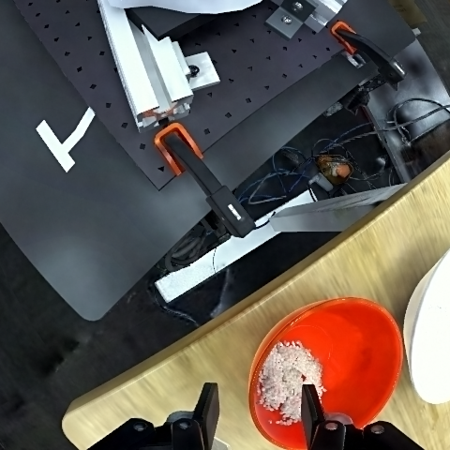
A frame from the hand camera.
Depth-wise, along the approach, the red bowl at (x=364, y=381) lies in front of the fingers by 46 mm.
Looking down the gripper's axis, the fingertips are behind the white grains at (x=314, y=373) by 53 mm.
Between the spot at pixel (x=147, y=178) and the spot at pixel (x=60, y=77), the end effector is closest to the spot at pixel (x=147, y=178).
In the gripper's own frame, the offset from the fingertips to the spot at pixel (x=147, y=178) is 98 mm to the left, 137 mm up and 85 mm forward.
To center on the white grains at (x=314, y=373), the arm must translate right.
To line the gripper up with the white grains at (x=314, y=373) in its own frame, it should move 39 mm to the right and 14 mm down.
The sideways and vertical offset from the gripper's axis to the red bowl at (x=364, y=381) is 77 mm to the right and 21 mm down.
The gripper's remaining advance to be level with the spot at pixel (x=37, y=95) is 43 mm.
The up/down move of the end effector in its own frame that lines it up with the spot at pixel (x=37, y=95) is 217 mm up.
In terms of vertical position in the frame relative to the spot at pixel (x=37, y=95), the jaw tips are further down.
